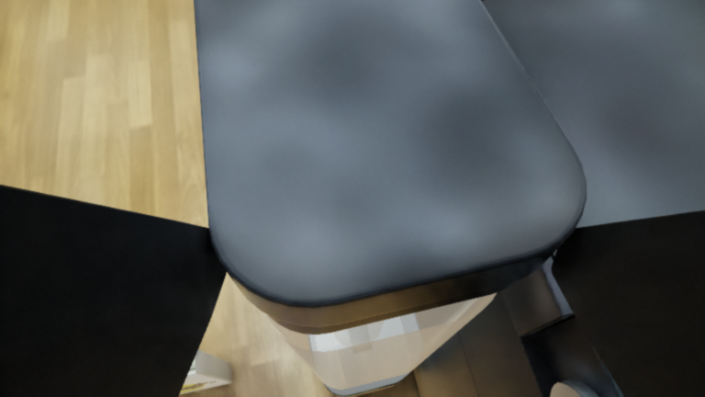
What is the depth separation between the point at x=337, y=258 and the point at x=439, y=73, the farther of the two in mm? Number only.
25
Can you measure the point at x=141, y=31 to the point at x=64, y=10 in mm? Number only.
125
What distance is the water tank lid at x=319, y=128 from the camera at in mm? Number only.
97
I need the actual distance from the point at x=254, y=35 to the water tank lid at x=319, y=128, not the on-screen one. In mm, please. Number only.
37
